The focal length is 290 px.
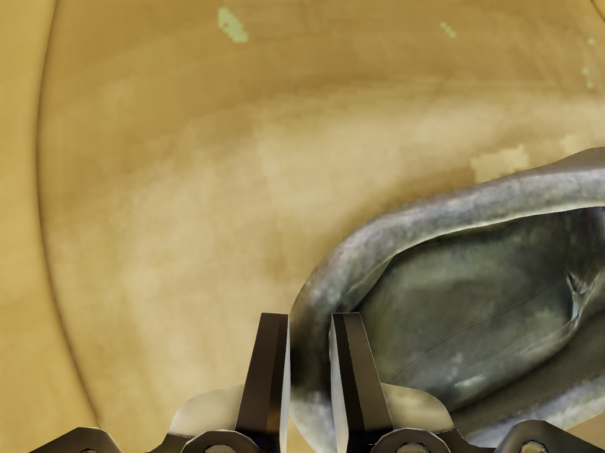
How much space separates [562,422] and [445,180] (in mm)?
130

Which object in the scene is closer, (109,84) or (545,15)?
(109,84)

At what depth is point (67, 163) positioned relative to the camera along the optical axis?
0.13m

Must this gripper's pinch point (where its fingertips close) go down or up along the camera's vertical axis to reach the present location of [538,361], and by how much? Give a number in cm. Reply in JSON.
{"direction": "down", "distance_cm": 2.2}

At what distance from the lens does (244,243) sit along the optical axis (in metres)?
0.14

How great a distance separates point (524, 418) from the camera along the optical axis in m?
0.06

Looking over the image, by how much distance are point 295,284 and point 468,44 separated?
20.2 cm

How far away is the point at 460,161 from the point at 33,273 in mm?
249

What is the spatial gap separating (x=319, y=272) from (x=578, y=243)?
0.12m

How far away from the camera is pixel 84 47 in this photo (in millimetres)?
135

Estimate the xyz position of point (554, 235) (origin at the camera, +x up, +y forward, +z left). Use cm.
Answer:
(-0.4, 9.1, -10.5)

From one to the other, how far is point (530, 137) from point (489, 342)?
160 mm

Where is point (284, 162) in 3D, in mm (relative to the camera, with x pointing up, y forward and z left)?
(31, 140, 9)

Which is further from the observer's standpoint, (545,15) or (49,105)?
(545,15)

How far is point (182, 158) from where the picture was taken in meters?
0.14

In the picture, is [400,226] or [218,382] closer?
[400,226]

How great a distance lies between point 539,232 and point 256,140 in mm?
136

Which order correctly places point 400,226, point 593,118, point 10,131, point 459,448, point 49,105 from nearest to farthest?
1. point 459,448
2. point 400,226
3. point 10,131
4. point 49,105
5. point 593,118

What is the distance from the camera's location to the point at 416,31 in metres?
0.15

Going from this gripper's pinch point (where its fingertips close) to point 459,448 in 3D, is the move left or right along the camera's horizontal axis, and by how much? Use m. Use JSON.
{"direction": "right", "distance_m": 0.023}

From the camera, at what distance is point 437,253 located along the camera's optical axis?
0.314 feet

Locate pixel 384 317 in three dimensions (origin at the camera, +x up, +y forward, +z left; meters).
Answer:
(-0.028, 0.085, -0.025)

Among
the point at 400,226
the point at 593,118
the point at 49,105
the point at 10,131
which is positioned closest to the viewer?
the point at 400,226

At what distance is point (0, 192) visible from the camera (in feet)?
0.31

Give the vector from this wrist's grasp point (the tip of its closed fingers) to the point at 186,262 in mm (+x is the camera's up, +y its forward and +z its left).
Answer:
(15, 58, 57)

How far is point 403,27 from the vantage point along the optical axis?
154mm

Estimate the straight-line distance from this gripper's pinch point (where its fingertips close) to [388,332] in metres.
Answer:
0.03
